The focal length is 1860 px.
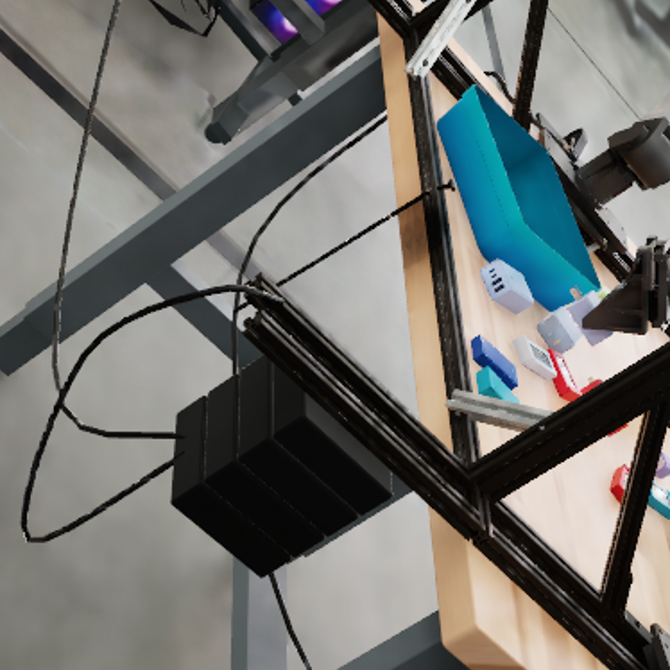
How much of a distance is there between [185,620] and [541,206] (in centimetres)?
93.6

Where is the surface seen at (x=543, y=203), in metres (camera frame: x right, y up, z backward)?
(0.265, 0.167, -2.357)

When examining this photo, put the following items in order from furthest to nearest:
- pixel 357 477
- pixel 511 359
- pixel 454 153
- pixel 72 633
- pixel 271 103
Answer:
pixel 271 103 > pixel 72 633 > pixel 454 153 > pixel 511 359 > pixel 357 477

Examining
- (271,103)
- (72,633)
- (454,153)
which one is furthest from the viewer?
(271,103)

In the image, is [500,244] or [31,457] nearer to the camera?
[500,244]

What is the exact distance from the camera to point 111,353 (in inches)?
123.57

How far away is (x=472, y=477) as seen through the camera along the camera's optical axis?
1.690 m

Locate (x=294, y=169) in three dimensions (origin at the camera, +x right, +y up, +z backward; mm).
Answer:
(-56, 233, -2624)

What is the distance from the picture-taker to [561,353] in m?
2.177

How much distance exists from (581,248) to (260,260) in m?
1.637

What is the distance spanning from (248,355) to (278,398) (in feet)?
4.099

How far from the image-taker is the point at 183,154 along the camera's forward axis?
3831 millimetres

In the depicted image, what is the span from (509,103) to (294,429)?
1.239m

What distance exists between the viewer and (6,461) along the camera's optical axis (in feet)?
8.898

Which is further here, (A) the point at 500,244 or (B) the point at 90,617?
(B) the point at 90,617

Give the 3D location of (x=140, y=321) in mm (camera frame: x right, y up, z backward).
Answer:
(-341, 23, -3285)

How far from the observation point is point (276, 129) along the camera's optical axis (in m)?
2.595

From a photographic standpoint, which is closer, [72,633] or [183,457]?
[183,457]

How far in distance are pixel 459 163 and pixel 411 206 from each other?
156mm

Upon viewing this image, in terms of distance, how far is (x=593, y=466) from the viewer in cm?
207.7

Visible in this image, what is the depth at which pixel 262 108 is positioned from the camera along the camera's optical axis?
4.027m

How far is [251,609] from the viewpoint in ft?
7.950

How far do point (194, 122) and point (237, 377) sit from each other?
2.378 metres
